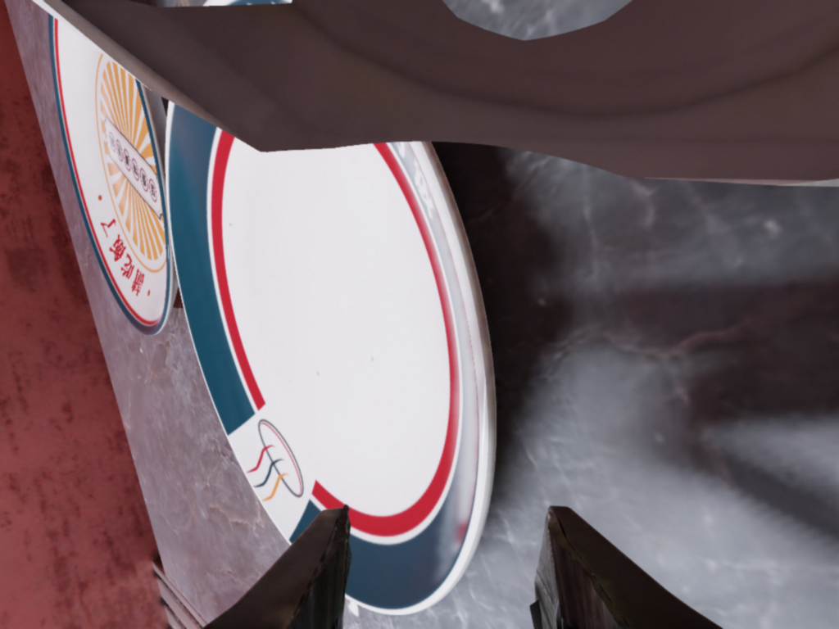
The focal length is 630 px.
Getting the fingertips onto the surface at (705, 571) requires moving 1.9 inches right, 0.4 inches down and 0.3 inches forward.
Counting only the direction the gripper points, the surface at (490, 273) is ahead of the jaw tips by 2.0 inches.
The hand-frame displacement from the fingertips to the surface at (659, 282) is 1.4 inches right, 1.5 inches up and 0.8 inches forward.
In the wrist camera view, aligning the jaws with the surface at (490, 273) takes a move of 0.5 inches right and 1.2 inches up.
